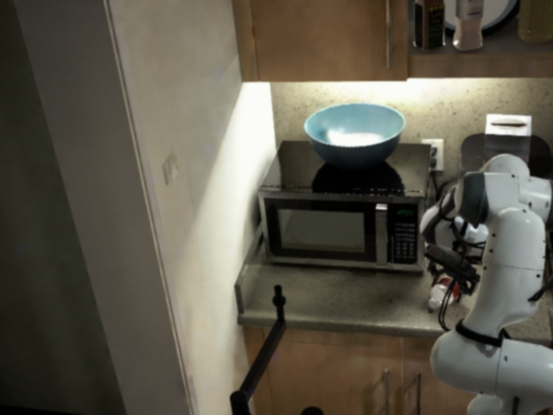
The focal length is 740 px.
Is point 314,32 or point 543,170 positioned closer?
point 314,32

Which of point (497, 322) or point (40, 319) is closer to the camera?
point (497, 322)

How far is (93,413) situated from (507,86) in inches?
79.45

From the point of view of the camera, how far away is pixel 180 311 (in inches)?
65.23

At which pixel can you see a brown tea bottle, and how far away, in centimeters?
(431, 40), 193.1 centimeters

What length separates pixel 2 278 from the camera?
8.795 feet

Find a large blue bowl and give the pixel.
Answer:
(382, 130)

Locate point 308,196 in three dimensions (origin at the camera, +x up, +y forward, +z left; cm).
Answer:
(3.1, 211.9, -9.0)

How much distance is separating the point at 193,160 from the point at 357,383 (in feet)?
2.981

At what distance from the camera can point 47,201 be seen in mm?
2434

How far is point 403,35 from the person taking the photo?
74.50 inches

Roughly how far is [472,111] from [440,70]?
383mm

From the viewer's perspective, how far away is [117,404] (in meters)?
2.922

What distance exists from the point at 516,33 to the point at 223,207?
3.004ft

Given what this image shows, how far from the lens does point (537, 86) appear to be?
219.4 cm

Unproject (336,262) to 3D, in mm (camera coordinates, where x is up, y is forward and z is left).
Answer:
(-165, 2221, -180)

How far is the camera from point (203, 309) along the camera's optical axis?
1.817 metres

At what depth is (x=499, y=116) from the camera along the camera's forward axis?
2.096m

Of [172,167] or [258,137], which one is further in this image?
[258,137]

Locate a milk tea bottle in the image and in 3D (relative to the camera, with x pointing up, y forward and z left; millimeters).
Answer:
(473, 11), at (494, 1871, -496)
